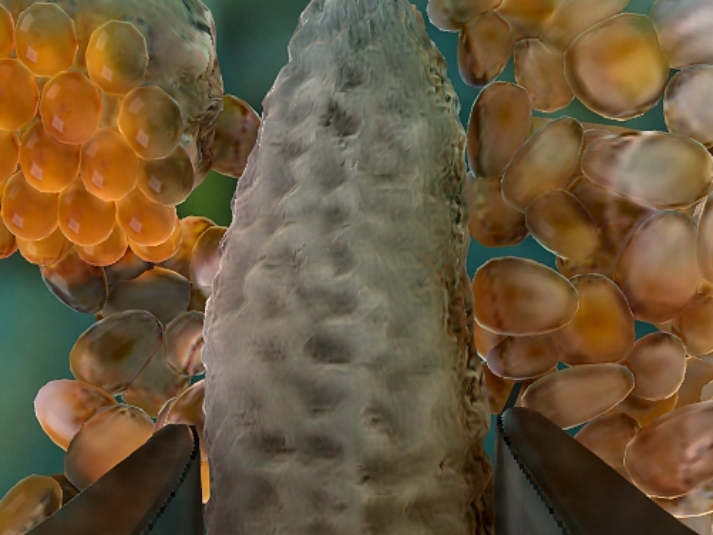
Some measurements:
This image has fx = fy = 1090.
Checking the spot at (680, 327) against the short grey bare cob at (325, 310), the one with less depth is the short grey bare cob at (325, 310).
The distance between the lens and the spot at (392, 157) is 100 mm.
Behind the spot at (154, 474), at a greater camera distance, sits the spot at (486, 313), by 27 mm.
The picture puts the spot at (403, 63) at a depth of 104 mm.
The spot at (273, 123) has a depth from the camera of 103 mm.
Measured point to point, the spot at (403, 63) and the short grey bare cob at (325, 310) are 26 mm apart.
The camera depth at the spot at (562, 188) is 120 mm.
